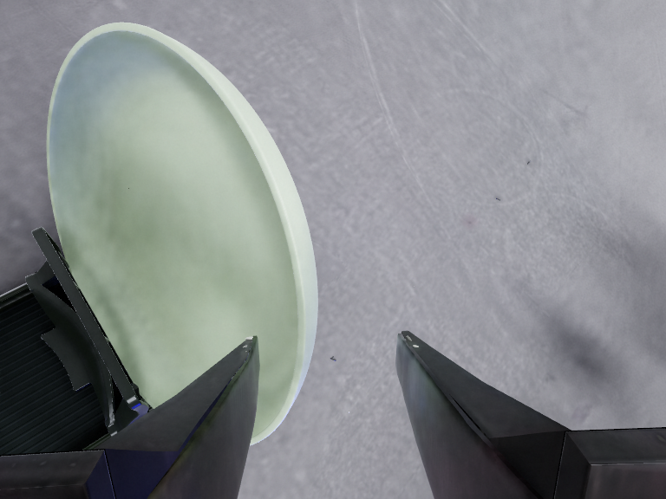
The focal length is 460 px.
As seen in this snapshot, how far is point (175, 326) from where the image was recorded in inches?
10.38

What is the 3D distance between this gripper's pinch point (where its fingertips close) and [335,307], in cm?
18.9

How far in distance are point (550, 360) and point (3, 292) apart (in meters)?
0.37

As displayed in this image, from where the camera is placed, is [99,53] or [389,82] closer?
[99,53]

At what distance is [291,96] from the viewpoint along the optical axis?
0.38 metres

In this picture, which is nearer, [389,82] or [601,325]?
[601,325]

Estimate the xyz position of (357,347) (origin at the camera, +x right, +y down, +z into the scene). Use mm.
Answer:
(17, 68, 315)

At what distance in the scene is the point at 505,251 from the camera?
1.197 feet

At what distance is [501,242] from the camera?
0.37m

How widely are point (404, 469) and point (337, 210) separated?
0.602 feet

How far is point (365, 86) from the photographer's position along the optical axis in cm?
39.6

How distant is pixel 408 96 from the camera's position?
401 millimetres

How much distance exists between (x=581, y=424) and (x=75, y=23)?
19.19 inches

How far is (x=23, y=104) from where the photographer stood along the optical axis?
0.33 m

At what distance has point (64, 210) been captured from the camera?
0.880ft

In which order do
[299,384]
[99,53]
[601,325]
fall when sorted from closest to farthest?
[299,384] → [99,53] → [601,325]

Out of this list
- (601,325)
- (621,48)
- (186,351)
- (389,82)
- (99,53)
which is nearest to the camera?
(99,53)

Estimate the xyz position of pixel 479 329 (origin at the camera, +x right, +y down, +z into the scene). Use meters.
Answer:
(0.107, 0.059, 0.337)

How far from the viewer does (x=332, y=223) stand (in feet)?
1.13

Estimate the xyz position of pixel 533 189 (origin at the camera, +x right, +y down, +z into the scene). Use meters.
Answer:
(0.171, -0.051, 0.392)

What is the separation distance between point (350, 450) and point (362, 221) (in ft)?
0.53

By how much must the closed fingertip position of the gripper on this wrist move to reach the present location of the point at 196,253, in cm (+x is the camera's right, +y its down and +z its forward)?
(-6.6, -2.8, 9.6)

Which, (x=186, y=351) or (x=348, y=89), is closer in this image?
(x=186, y=351)

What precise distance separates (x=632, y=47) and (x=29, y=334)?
0.60m

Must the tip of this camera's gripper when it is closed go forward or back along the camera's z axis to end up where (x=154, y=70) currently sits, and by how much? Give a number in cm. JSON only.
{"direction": "forward", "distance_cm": 7.1}

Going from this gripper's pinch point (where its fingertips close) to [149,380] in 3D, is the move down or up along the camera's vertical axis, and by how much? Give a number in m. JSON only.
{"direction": "down", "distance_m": 0.046}

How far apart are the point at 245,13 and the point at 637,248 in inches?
15.44
